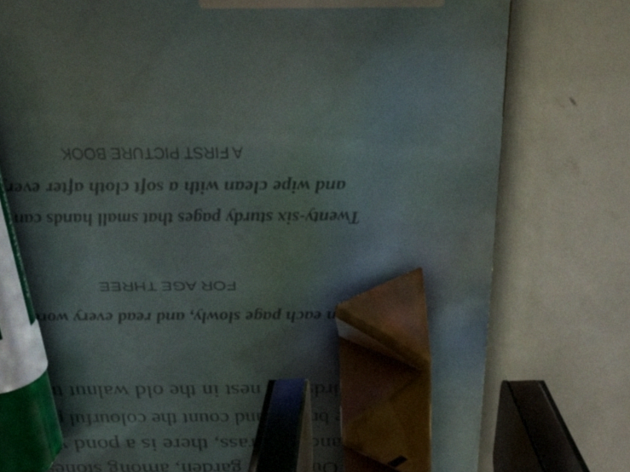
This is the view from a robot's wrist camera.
[INFO] the point at (x=111, y=272) camera depth: 158 millimeters
[INFO] depth reading for the point at (x=519, y=219): 162 millimeters
[INFO] point-to-point distance the point at (x=41, y=323)–the point at (x=73, y=302): 10 millimeters
[INFO] viewer distance to the point at (x=70, y=8): 139 millimeters
[INFO] line length the point at (x=141, y=379) to the point at (x=111, y=272): 30 millimeters
[INFO] estimated depth of the point at (x=73, y=302): 161 millimeters
